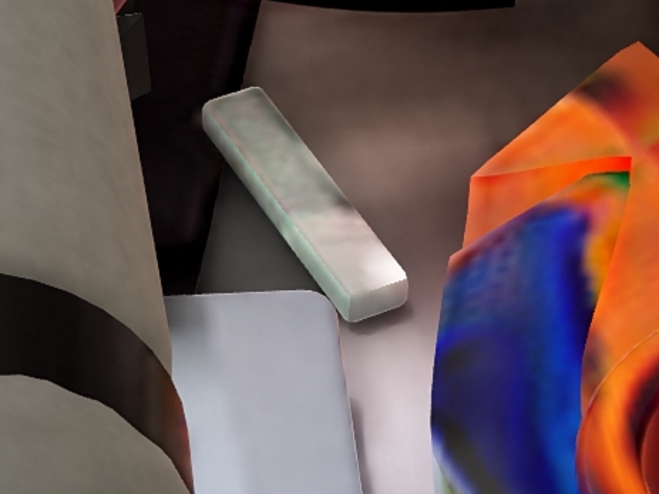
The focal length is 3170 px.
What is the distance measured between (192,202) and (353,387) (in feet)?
0.245

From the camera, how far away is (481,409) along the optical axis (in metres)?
0.707

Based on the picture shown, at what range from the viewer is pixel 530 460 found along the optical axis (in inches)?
27.41

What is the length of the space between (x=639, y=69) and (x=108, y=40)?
323 millimetres

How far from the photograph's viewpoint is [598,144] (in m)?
0.760

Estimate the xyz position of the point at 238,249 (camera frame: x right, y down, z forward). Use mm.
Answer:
(-23, 1, 806)

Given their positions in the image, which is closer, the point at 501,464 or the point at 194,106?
the point at 501,464

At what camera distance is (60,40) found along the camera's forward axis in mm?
459

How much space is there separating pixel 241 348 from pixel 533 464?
83 millimetres

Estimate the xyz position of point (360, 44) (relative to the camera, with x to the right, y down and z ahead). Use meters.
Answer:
(0.009, -0.055, 0.866)

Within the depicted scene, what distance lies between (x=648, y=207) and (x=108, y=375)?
36.0cm

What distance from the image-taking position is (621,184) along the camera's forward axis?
0.757 m

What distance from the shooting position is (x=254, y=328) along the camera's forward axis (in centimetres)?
74.6

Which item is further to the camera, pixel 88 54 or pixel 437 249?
pixel 437 249

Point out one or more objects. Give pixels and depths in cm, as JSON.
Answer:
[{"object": "pale rectangular bar", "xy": [323, 235], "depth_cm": 79.4}]

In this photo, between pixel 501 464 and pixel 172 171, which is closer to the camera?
pixel 501 464

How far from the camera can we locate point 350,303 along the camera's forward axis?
0.781 metres

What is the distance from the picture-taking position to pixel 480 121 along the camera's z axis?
2.771 feet
